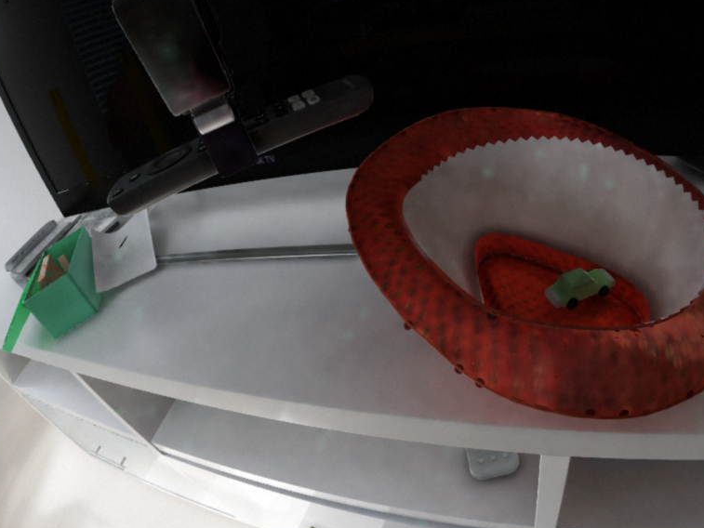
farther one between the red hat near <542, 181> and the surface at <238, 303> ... the surface at <238, 303>
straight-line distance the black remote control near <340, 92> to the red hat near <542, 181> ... 17 centimetres
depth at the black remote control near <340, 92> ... 23 centimetres
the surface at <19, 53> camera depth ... 52 centimetres
